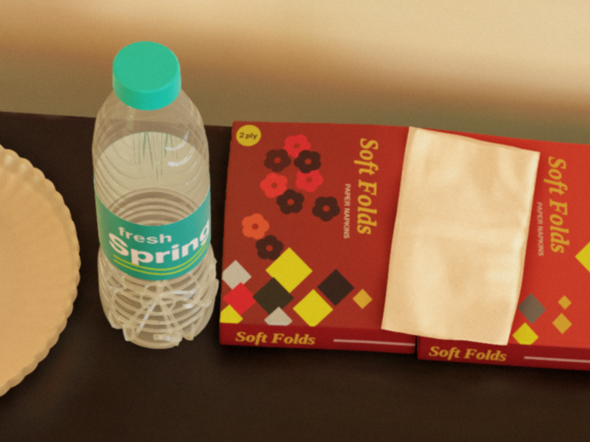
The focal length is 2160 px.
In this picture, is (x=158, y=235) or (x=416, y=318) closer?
(x=158, y=235)

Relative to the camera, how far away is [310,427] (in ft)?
3.717

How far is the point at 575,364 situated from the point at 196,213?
233 mm

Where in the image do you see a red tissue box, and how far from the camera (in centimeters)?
[292, 179], 119.8 centimeters

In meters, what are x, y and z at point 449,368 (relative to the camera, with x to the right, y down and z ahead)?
(0.083, 0.079, 1.156)

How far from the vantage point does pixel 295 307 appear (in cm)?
115.2

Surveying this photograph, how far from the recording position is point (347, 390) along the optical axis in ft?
3.760

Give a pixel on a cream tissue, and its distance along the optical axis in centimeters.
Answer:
(478, 187), 119.3 centimeters

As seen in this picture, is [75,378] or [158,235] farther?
[75,378]

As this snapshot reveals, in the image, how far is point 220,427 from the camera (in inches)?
44.54

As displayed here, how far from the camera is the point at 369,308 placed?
1.153 m

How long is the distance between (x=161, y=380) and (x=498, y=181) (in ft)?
0.713

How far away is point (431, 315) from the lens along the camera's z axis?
1.148m

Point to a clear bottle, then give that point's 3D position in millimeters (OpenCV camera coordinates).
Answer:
[131, 177], at (-78, -21, 1026)

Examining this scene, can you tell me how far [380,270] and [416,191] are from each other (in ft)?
0.176

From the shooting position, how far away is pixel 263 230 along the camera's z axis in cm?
117.9

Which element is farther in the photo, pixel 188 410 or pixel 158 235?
pixel 188 410

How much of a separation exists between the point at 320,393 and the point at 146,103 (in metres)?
0.225

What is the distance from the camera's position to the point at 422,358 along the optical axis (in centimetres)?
115.6

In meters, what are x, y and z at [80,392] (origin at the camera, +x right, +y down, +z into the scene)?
(-0.113, 0.091, 1.141)
